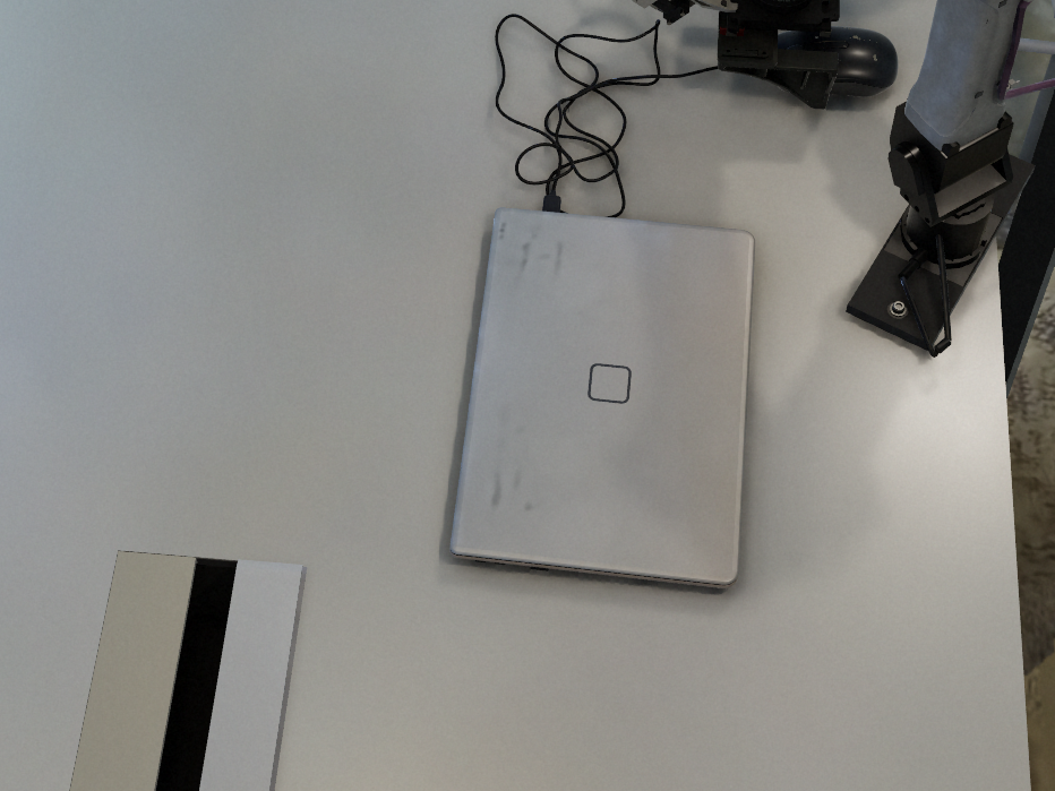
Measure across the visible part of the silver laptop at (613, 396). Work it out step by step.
Real size: about 21.8 cm
Opposite edges: (472, 383), (746, 410)
Apparent size = sqrt((746 - 472)^2 + (410 - 383)^2) = 275 px
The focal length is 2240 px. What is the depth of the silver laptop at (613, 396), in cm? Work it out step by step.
Depth = focal length * real size / apparent size = 2240 * 21.8 / 275 = 177.6 cm
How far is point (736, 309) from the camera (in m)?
1.82
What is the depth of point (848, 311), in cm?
182.5
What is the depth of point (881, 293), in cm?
182.3
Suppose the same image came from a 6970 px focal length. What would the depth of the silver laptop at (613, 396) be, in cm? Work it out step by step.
Depth = focal length * real size / apparent size = 6970 * 21.8 / 275 = 552.5 cm
